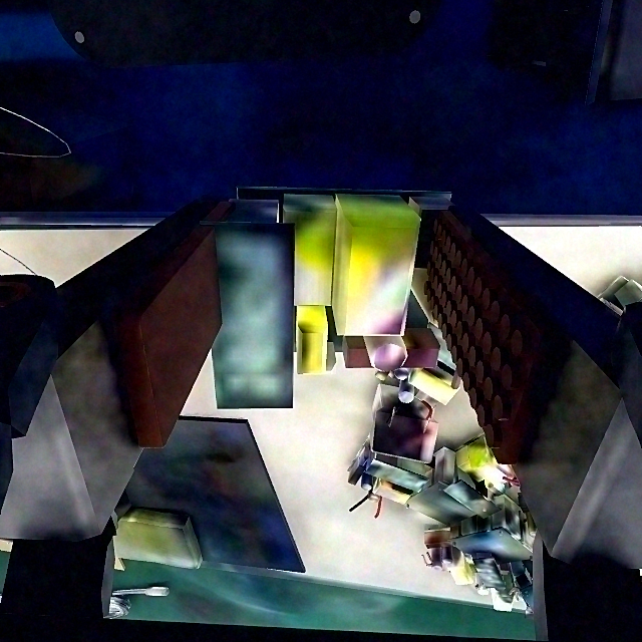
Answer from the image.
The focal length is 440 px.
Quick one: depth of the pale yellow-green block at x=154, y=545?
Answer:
around 0.451 meters
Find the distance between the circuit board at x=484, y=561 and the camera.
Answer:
around 0.354 meters
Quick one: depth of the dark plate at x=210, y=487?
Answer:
around 0.407 meters
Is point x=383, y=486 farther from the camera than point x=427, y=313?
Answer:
yes
